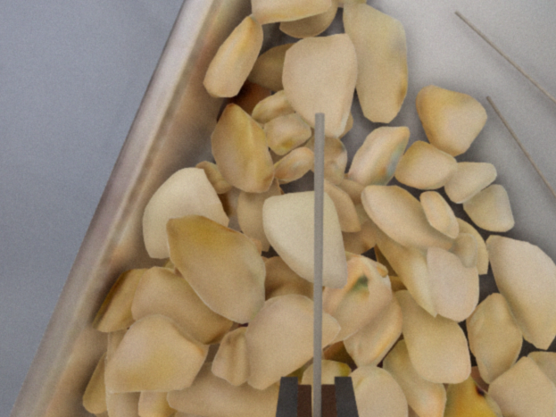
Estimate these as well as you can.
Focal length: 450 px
[request] The food slice located at 244,140 left of the gripper?
A) Yes
B) No
[reply] A
[request] Tell me the up/down offset of the food slice located at 244,140 relative to the end effector's line of sight in the wrist image.
A) up 1.5 inches
B) down 1.5 inches
[reply] A
[request] Ignoring left-right and up-down, how far ahead of the fingers along the gripper's axis is the food slice located at 244,140?
A) 0.9 inches
B) 3.3 inches
C) 6.3 inches
D) 1.7 inches
[reply] B
